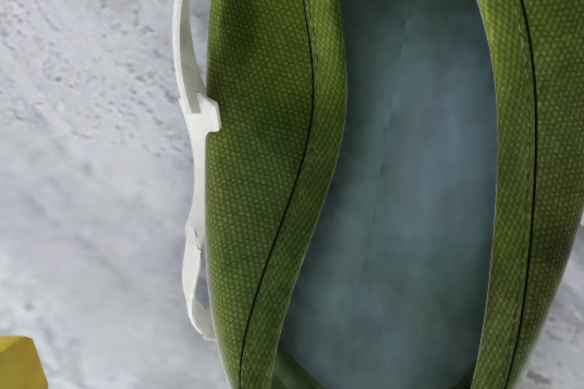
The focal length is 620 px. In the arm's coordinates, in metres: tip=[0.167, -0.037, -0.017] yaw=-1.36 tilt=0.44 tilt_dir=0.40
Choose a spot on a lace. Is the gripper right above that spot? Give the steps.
Lace: at (191, 89)
Where the gripper would land: (366, 275)
Offset right in the image ≈ -0.032 m
Offset up in the image ≈ 0.043 m
Image right, in the arm's axes = (cos(yaw), sin(yaw)) = (cos(-1.36), sin(-1.36)) = (0.209, -0.978)
Image up, in the arm's axes = (-sin(yaw), cos(yaw)) = (0.978, 0.209)
Move = offset right × image right + offset up × image up = -0.032 × (0.209, -0.978) + 0.043 × (0.978, 0.209) = (0.035, 0.040) m
New position = tip + move = (0.167, -0.037) + (0.035, 0.040) = (0.202, 0.003) m
Distance to move = √(0.035² + 0.040²) = 0.053 m
Lined up (within 0.02 m)? 0.053 ≥ 0.02, so no
